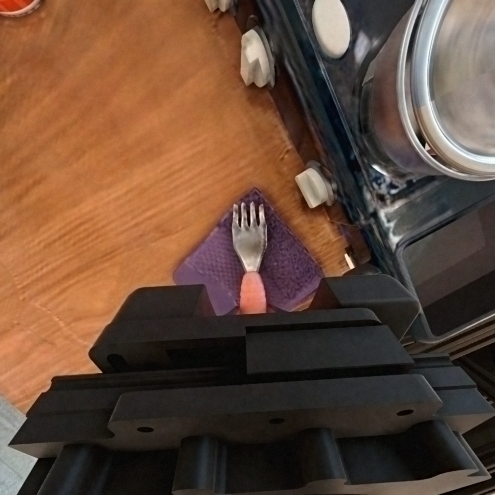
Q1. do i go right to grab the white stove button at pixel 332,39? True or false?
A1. true

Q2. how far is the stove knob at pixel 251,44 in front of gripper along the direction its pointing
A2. roughly 5.5 centimetres

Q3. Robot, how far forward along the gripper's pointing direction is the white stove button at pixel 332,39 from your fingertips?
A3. roughly 4.1 centimetres

